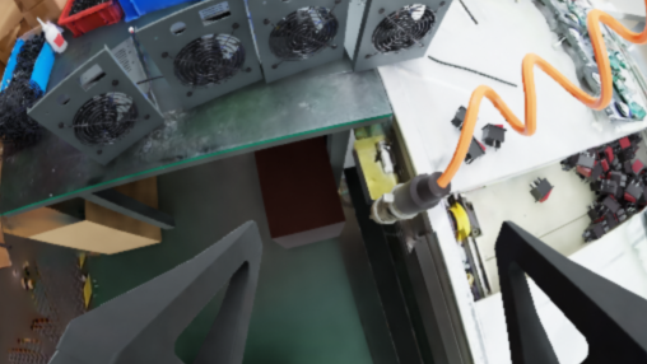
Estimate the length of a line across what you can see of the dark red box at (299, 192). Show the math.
Physical size ≈ 18.9 cm
Edges: (263, 201), (336, 184)
Apparent size = √((336 − 263)² + (201 − 184)²) = 75 px
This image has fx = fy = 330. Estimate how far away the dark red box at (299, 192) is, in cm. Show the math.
Distance from the camera = focal length × physical size ÷ apparent size = 330 × 18.9 ÷ 75 = 83.2 cm
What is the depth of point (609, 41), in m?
0.53
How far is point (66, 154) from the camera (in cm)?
35.1
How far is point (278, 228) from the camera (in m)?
0.77
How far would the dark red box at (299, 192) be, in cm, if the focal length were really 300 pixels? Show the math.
Distance from the camera = focal length × physical size ÷ apparent size = 300 × 18.9 ÷ 75 = 75.6 cm
